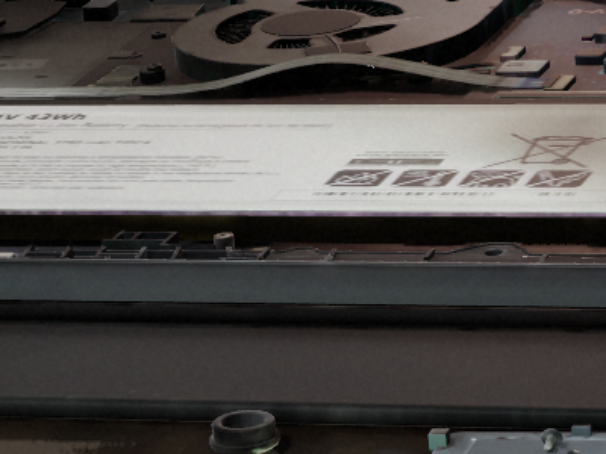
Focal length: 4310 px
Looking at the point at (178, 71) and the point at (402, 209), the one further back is the point at (178, 71).
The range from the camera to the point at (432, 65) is 102 centimeters.
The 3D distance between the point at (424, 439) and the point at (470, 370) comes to 3 centimeters.
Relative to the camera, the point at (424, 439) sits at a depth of 83 centimeters.
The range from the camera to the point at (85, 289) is 90 centimeters.
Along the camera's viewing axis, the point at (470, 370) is 85 centimeters out.
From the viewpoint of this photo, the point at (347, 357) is 87 centimeters away.
